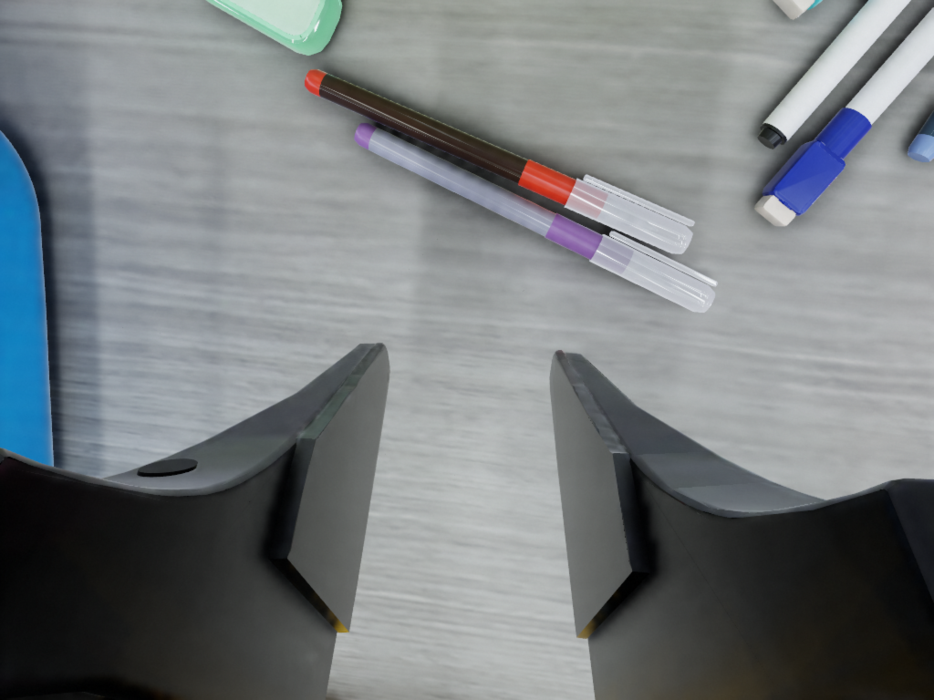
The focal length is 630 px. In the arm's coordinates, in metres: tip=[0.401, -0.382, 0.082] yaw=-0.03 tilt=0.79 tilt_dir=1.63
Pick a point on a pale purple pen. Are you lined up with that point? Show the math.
Pale purple pen: pixel (526, 213)
Going straight down, the gripper lands at: (495, 296)
Error right in the image ≈ 0.011 m
Error up in the image ≈ 0.030 m
Image right, in the arm's axes = (cos(yaw), sin(yaw)) = (cos(-0.03), sin(-0.03)) = (1.000, -0.030)
Image up, in the arm's axes = (-sin(yaw), cos(yaw)) = (0.030, 1.000)
Move = error right * image right + error up * image up = 0.011 * (1.000, -0.030) + 0.030 * (0.030, 1.000) = (0.012, 0.030) m
Target = tip + move = (0.401, -0.382) + (0.012, 0.030) = (0.413, -0.352) m
Distance to move = sqrt(0.012^2 + 0.030^2) = 0.032 m
Lined up (within 0.02 m)? 0.032 >= 0.02, so no
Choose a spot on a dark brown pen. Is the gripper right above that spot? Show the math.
Dark brown pen: pixel (452, 141)
Going straight down, the gripper lands at: (495, 296)
Error right in the image ≈ -0.016 m
Error up in the image ≈ 0.054 m
Image right, in the arm's axes = (cos(yaw), sin(yaw)) = (cos(-0.03), sin(-0.03)) = (1.000, -0.030)
Image up, in the arm's axes = (-sin(yaw), cos(yaw)) = (0.030, 1.000)
Move = error right * image right + error up * image up = -0.016 * (1.000, -0.030) + 0.054 * (0.030, 1.000) = (-0.014, 0.054) m
Target = tip + move = (0.401, -0.382) + (-0.014, 0.054) = (0.387, -0.328) m
Distance to move = sqrt((-0.014)^2 + 0.054^2) = 0.056 m
Lined up (within 0.02 m)? 0.056 >= 0.02, so no
